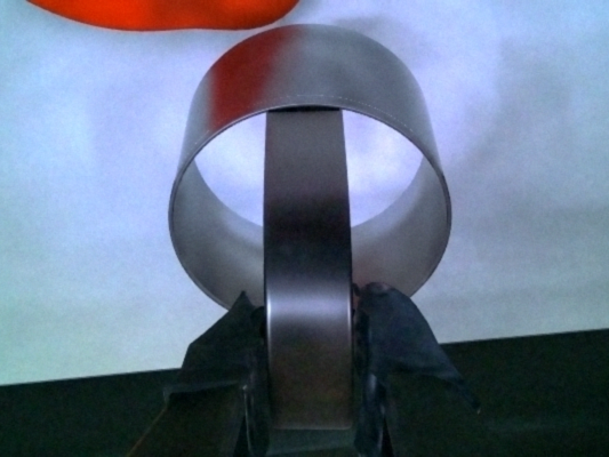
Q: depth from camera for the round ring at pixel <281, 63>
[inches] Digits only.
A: 6.6
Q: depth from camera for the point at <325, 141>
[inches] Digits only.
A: 5.8
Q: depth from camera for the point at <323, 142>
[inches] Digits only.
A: 5.8
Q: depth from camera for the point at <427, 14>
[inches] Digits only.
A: 9.1
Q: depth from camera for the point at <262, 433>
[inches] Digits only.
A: 5.6
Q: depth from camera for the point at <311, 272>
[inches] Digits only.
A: 5.3
